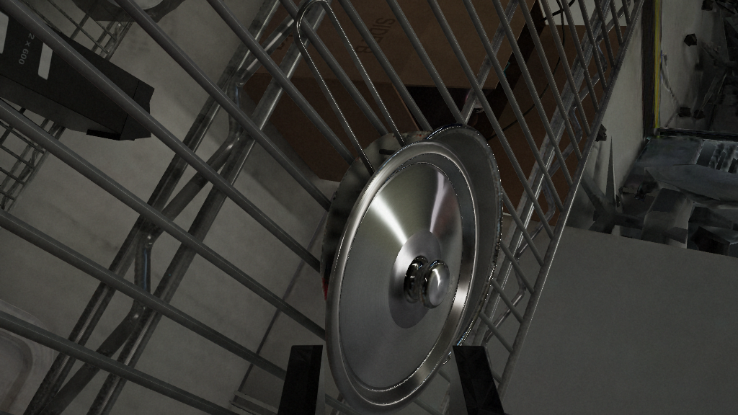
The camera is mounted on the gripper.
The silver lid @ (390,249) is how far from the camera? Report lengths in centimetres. Approximately 22.7 cm.
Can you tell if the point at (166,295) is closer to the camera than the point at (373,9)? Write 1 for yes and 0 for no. 1
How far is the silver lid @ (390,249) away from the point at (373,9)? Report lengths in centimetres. Approximately 92.2 cm.
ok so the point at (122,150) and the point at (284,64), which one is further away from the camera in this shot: The point at (122,150).
